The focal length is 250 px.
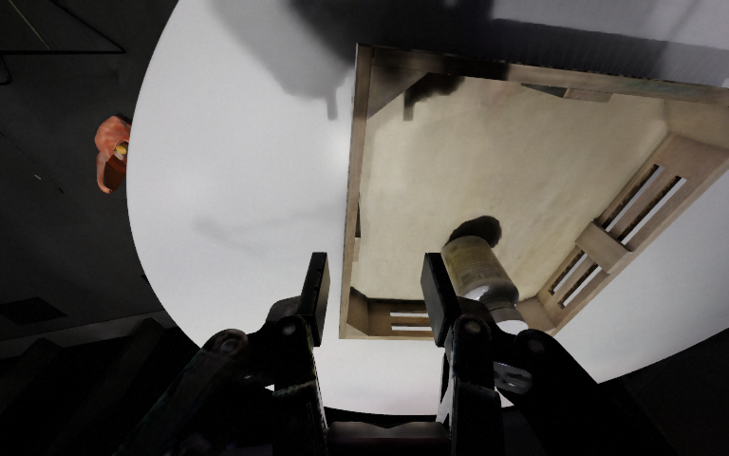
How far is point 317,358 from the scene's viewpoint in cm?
44.9

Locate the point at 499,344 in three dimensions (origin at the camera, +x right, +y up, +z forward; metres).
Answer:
(0.047, -0.040, 0.087)

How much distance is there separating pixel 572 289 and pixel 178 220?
1.470ft

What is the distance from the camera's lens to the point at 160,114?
19.9 centimetres

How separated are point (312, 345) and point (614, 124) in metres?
0.290

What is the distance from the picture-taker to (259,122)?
205 millimetres

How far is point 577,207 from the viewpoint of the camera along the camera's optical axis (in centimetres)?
26.4

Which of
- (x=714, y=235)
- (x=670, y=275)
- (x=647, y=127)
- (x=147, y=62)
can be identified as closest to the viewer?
(x=647, y=127)

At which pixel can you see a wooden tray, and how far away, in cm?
(546,125), 21.1 cm

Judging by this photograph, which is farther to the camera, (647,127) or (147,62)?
(147,62)

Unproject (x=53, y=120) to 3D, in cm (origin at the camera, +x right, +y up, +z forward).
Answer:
(-140.4, 48.7, 114.1)

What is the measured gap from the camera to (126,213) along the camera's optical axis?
1.440 metres

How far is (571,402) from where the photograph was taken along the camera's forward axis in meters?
0.068

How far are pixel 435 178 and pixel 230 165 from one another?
0.615 feet

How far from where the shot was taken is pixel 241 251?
28.9 centimetres

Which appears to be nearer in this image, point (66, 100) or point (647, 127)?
point (647, 127)

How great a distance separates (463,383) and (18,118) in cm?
197.2

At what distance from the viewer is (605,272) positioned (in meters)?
0.262
